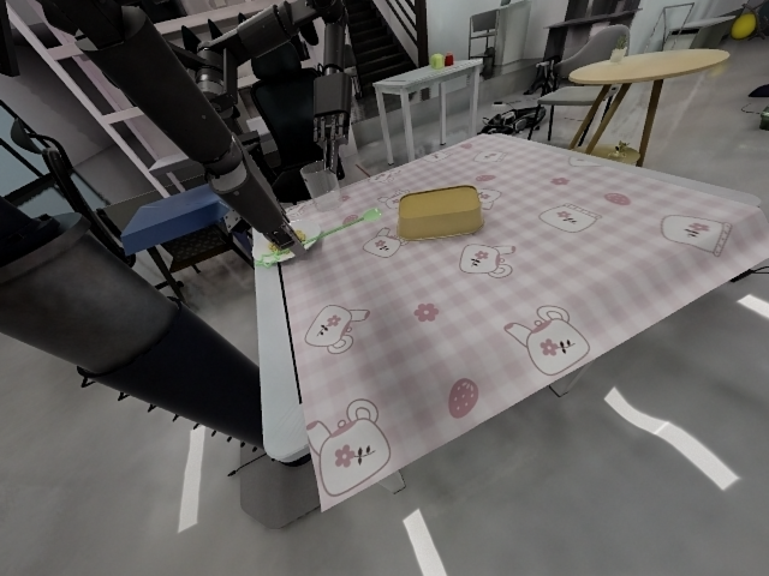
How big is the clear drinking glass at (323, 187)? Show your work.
Real size ≈ 12.3 cm
Edges: (313, 163), (333, 208)
Apparent size = √((333 - 313)² + (208 - 163)²) = 49 px
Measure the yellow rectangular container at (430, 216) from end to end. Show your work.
Real size ≈ 14.8 cm
Edges: (397, 220), (480, 207)
Apparent size = √((480 - 397)² + (220 - 207)²) = 84 px
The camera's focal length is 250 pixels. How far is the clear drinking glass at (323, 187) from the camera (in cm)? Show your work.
Distance = focal length · real size / apparent size = 250 · 12.3 / 49 = 62.8 cm
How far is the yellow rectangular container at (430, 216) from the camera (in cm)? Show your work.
Distance = focal length · real size / apparent size = 250 · 14.8 / 84 = 44.0 cm
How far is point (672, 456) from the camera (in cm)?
77.2
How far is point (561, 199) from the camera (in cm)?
48.3
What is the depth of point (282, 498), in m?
0.861
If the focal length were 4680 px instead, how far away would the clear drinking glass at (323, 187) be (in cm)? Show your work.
Distance = focal length · real size / apparent size = 4680 · 12.3 / 49 = 1174.8 cm
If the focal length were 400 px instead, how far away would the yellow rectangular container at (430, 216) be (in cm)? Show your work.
Distance = focal length · real size / apparent size = 400 · 14.8 / 84 = 70.5 cm
